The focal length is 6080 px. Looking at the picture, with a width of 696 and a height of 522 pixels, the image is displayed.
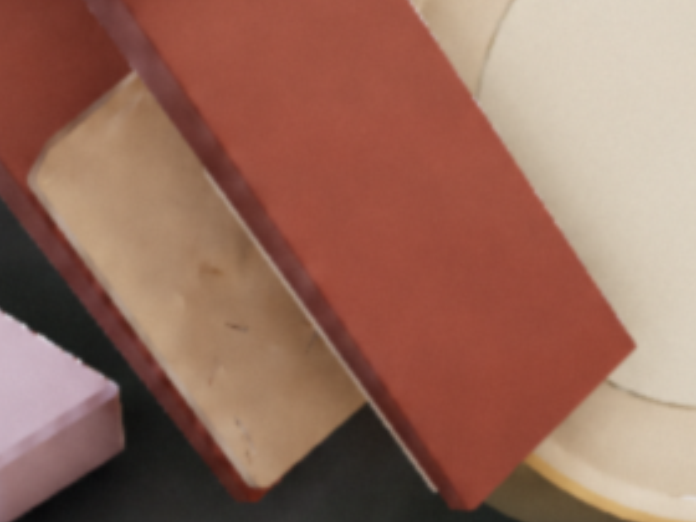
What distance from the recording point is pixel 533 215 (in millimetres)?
553

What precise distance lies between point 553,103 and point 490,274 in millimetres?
30

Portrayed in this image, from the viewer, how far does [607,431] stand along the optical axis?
0.57 m

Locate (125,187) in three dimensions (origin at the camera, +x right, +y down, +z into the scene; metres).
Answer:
(-0.021, -0.007, 0.575)

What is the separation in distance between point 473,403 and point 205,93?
4.0 cm

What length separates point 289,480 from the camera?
0.60 m

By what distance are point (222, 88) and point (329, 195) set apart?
0.01m

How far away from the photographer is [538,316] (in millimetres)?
554

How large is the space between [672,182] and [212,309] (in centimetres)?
4.5

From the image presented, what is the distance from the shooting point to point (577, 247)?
574 millimetres

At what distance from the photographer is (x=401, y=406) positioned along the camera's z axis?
1.791 ft

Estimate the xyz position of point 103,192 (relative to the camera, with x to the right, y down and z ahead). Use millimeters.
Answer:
(-23, -6, 574)

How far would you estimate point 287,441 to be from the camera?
584 millimetres

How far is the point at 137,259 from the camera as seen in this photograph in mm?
576

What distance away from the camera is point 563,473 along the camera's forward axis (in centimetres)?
56.8

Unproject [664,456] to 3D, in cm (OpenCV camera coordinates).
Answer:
(3.0, 1.8, 57.7)
